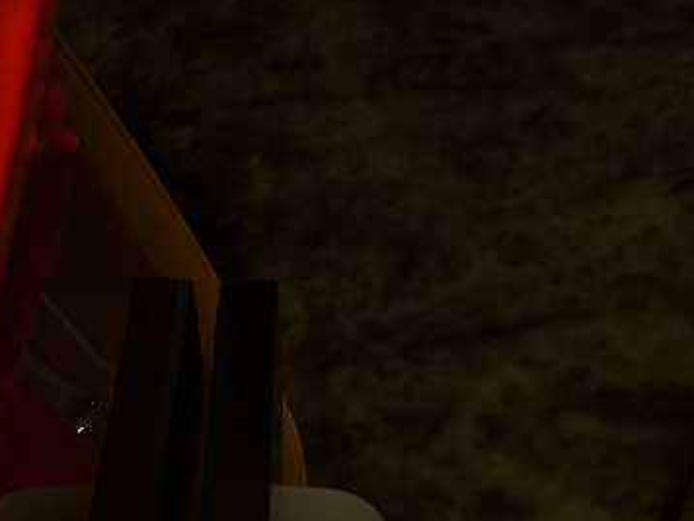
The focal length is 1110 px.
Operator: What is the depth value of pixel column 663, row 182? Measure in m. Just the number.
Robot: 0.408
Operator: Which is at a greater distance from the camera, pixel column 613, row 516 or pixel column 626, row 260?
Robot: pixel column 626, row 260
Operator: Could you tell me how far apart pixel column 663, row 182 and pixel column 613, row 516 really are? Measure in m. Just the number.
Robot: 0.131
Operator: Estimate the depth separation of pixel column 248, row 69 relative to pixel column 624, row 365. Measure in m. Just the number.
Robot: 0.160
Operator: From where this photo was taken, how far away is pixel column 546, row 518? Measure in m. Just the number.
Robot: 0.348
